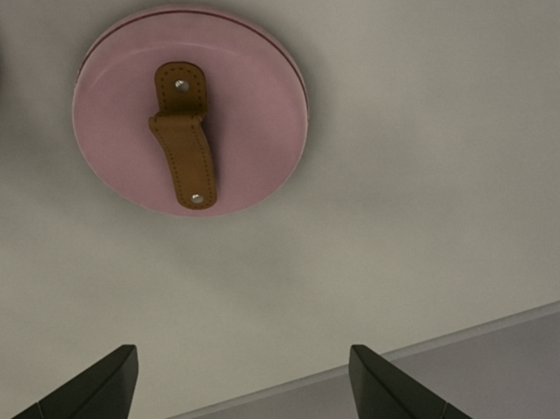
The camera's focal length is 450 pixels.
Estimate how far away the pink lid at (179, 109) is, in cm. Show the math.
Actual span ≈ 10.0 cm
Edge pixels: (73, 96), (308, 125)
Span in the image = √((308 - 73)² + (125 - 96)²) = 237 px
Depth = focal length × actual span / span in the image = 450 × 10.0 / 237 = 19.0 cm
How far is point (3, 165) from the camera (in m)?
0.243
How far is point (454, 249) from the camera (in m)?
0.299
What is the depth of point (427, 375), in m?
0.417
